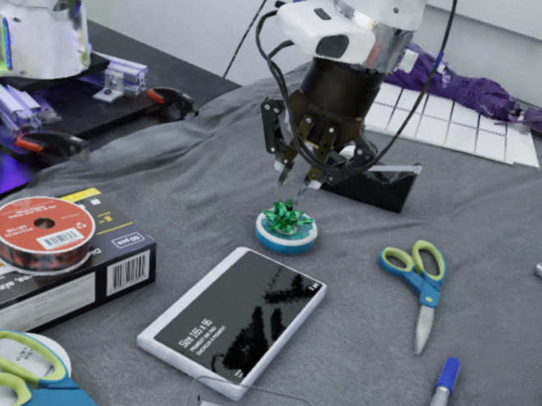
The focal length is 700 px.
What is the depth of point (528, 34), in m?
1.36
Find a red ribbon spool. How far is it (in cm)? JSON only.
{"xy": [40, 249], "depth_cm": 66.8}
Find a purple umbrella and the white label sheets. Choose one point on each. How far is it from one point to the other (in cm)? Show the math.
Purple umbrella: at (444, 81), depth ≈ 135.1 cm
White label sheets: at (433, 113), depth ≈ 128.8 cm
Gap across the image ≈ 7.6 cm
Depth gap = 135.1 - 128.8 = 6.3 cm
Distance = √(gap across the image² + depth gap²) = √(7.6² + 6.3²) = 9.9 cm
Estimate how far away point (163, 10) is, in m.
1.91
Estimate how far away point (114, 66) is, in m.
1.14
